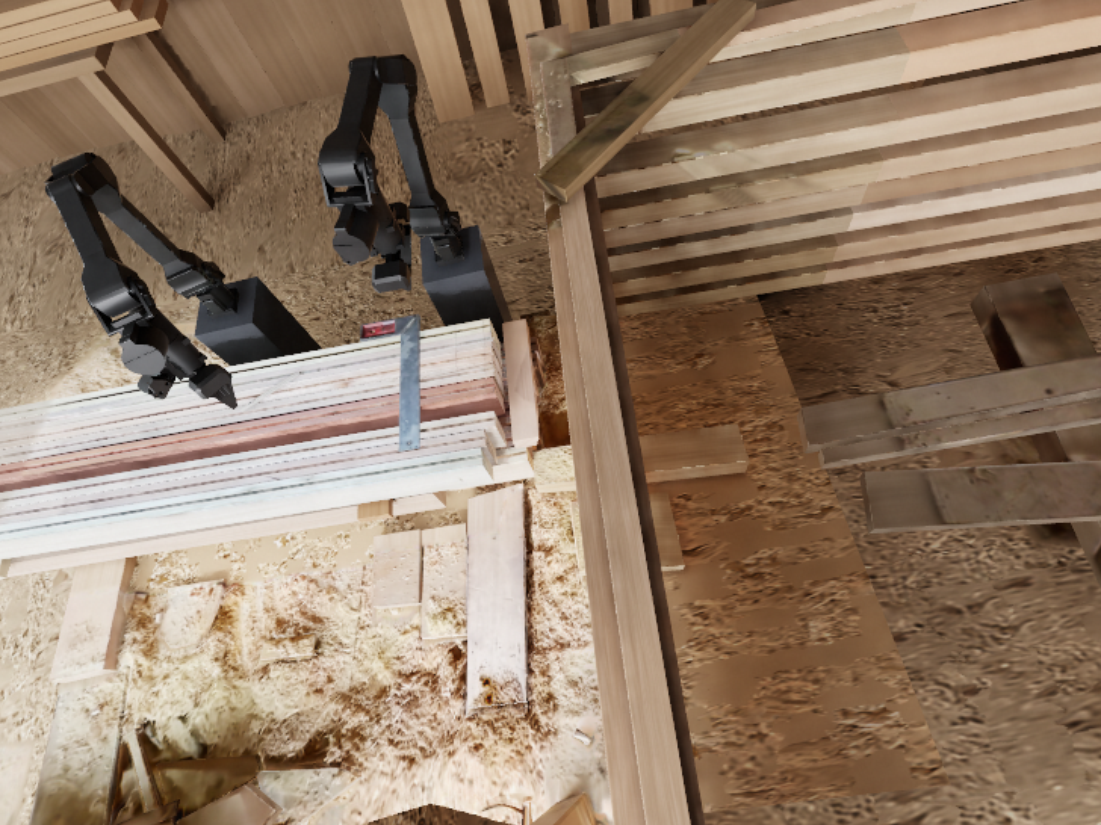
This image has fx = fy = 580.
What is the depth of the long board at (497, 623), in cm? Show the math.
Real size ~ 41.7 cm
Opposite edges: (497, 489), (497, 705)
Size in pixels = 705 - 489 = 216 px
Depth = focal length * real size / size in pixels = 580 * 41.7 / 216 = 112.0 cm
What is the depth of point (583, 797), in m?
0.936
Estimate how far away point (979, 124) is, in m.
0.902
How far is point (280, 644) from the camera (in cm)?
118.8
